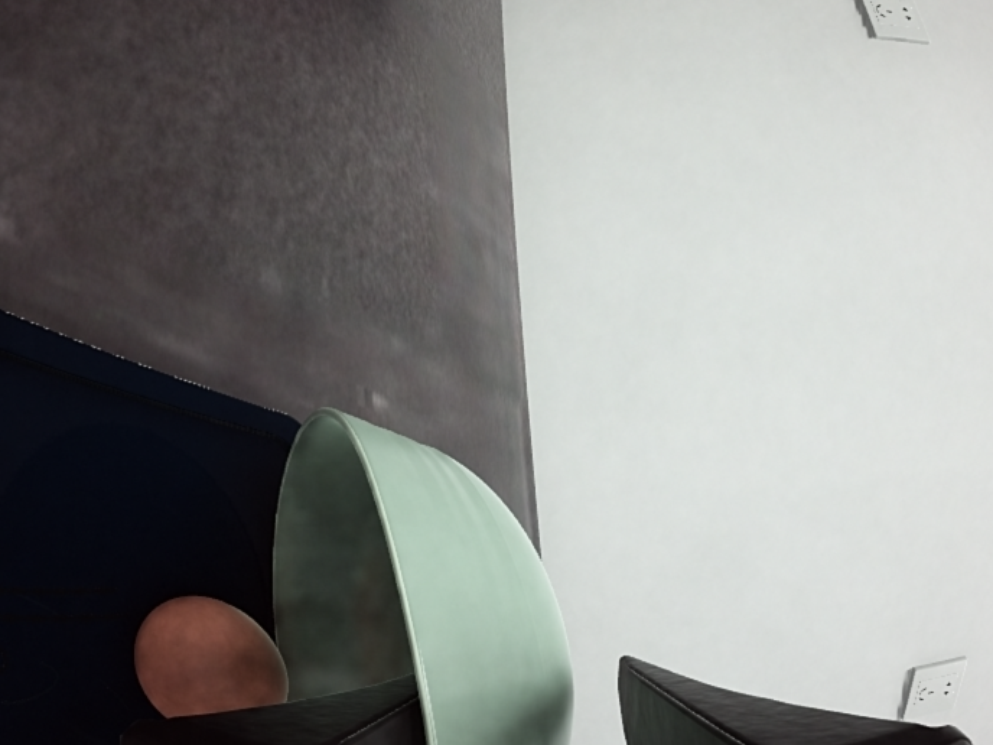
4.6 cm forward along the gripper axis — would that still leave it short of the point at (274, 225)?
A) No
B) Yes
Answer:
B
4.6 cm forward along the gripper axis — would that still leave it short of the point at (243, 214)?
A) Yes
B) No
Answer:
A
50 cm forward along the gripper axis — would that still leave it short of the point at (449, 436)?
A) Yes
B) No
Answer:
B
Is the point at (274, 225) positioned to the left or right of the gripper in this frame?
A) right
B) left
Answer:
B
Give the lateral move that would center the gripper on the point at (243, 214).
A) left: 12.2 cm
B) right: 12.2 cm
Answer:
A
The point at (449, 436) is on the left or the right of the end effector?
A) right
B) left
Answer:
B
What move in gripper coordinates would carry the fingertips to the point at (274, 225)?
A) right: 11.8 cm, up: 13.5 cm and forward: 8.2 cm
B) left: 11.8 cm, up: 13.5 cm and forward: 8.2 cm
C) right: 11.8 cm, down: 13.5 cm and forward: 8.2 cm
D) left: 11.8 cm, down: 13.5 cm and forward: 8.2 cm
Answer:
B
